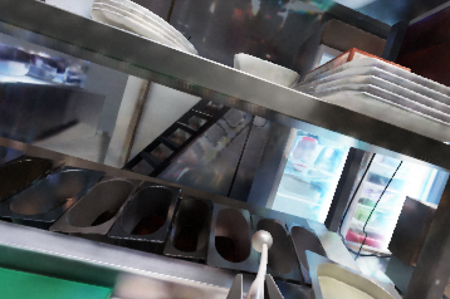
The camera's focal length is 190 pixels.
1. Quick sanity check: is the white plate located at 356,70 closer than 20 cm to the end effector tips? Answer yes or no.
No
